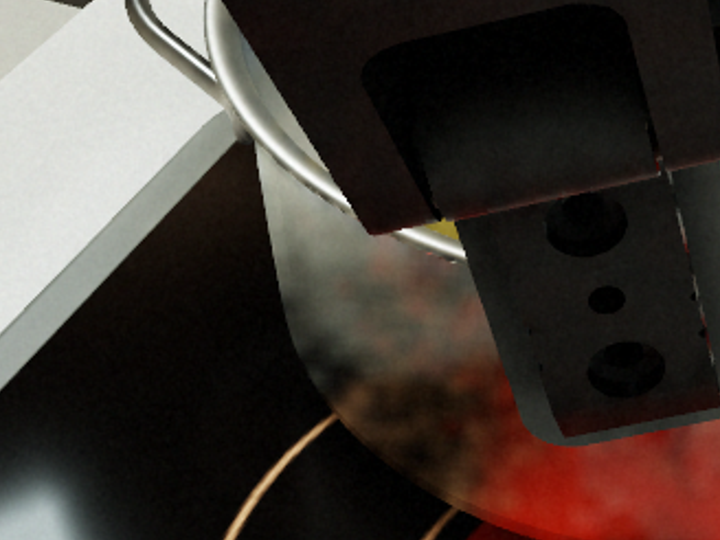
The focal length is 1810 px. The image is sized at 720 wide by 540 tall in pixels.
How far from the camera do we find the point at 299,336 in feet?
0.767

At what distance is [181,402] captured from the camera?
0.246m

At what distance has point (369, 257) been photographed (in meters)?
0.202

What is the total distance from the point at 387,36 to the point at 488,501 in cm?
12.4

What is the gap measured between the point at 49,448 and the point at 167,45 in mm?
55

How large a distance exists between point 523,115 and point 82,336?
6.12 inches

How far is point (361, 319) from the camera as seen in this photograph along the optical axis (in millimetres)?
210

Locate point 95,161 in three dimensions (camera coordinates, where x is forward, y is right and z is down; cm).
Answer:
(29.6, -4.2, -1.7)

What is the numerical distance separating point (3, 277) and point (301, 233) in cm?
7.6

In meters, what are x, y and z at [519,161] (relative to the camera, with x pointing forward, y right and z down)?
(0.113, 0.010, -0.007)

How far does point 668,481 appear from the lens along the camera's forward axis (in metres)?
0.201

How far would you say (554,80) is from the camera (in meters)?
0.111

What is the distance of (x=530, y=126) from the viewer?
0.112 metres

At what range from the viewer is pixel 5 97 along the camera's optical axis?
1.021ft

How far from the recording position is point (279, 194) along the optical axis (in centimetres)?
21.7

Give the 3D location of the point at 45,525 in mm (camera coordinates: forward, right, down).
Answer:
(231, -40, 32)
